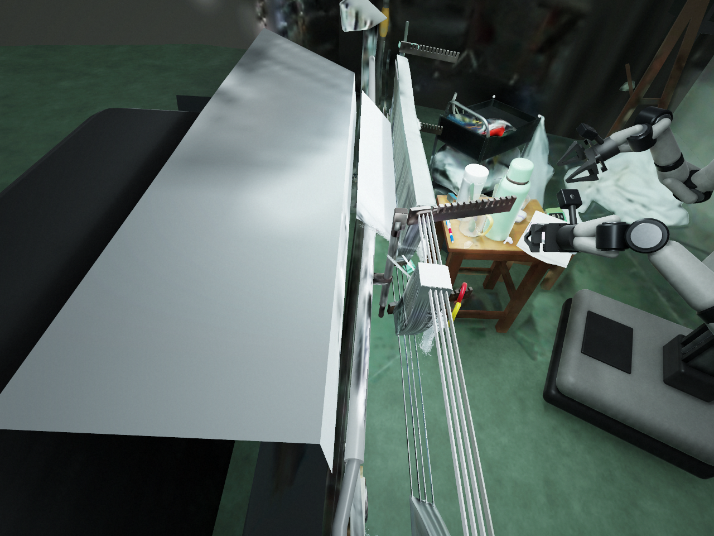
Query: Let me know whether the brown slotted comb plate @ 506,202 is farther from the camera than 60 inches.
[A] No
[B] Yes
Result: [A]
Query: Let me know whether the spot at pixel 52,296 is farther from the camera than 10 inches.
[A] No
[B] Yes
Result: [B]
Query: Let me know whether the clear mug @ 474,227 is farther from the camera than 30 inches.
[A] No
[B] Yes
Result: [B]
